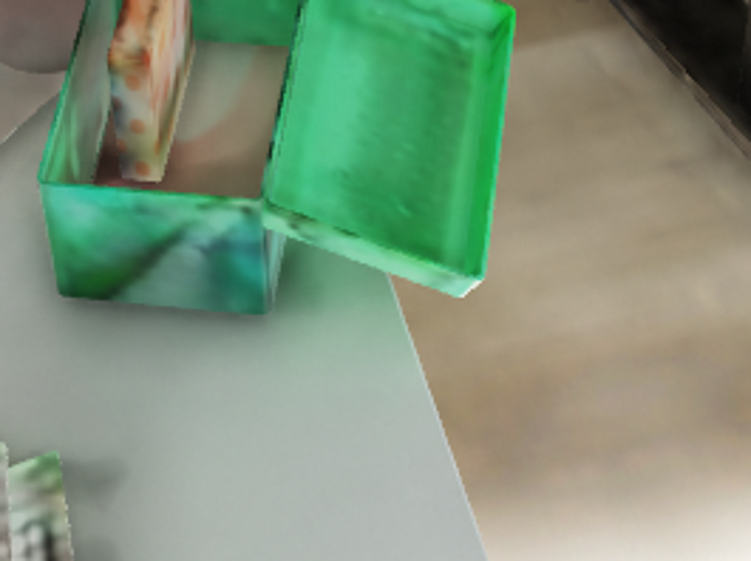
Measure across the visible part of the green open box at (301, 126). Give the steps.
Physical size ≈ 16.3 cm
Endpoints: (59, 100), (501, 149)
Size in the image = √((501 − 59)² + (149 − 100)²) = 445 px
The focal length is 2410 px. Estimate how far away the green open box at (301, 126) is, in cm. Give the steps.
Distance = focal length × physical size ÷ size in the image = 2410 × 16.3 ÷ 445 = 88.3 cm
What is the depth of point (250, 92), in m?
0.95
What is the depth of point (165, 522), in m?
0.82
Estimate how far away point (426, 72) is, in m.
0.91
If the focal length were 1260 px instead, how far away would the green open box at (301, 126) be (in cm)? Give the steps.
Distance = focal length × physical size ÷ size in the image = 1260 × 16.3 ÷ 445 = 46.2 cm
